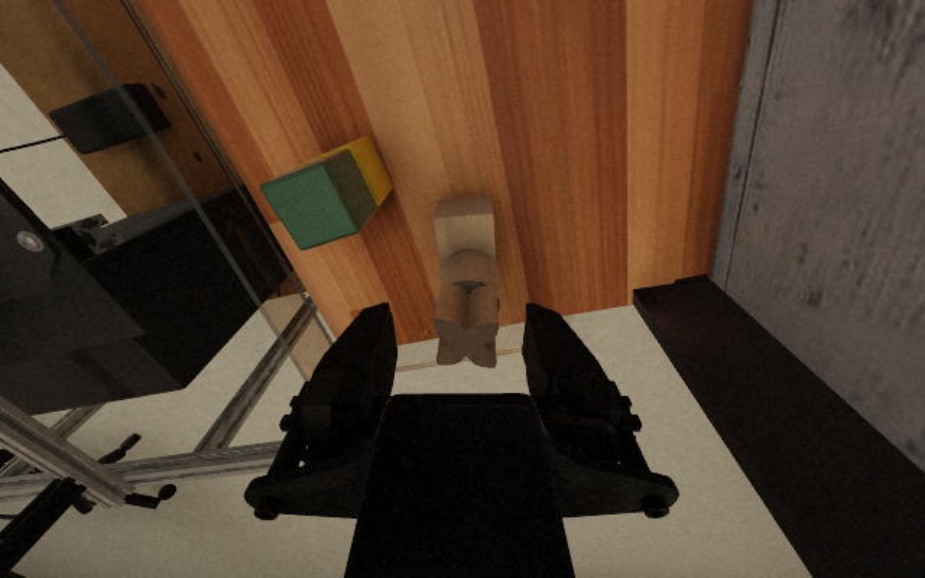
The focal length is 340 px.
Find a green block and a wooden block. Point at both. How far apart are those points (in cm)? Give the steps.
Green block: at (347, 204), depth: about 12.8 cm
Wooden block: at (474, 338), depth: about 12.7 cm
Difference across the image: about 7.0 cm
Depth difference = 12.8 - 12.7 = 0.1 cm
Total distance = sqrt(difference across the image^2 + depth difference^2) = sqrt(7.0^2 + 0.1^2) = 7.0 cm
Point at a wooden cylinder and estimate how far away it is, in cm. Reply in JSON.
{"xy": [469, 266], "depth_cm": 15.2}
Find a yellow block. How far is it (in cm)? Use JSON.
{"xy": [364, 151], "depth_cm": 15.7}
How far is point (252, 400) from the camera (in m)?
0.43
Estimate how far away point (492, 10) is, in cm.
14.1
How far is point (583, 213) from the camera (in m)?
0.19
